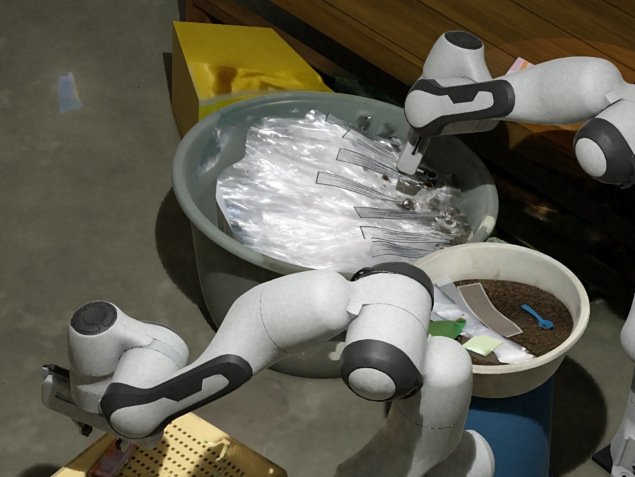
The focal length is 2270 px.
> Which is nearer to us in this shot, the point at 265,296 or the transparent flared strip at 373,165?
The point at 265,296, it seems.
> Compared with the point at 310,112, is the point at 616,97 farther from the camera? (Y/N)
N
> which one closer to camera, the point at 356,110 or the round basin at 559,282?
The round basin at 559,282 is nearer.
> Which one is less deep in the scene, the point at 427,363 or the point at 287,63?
The point at 427,363, it seems.
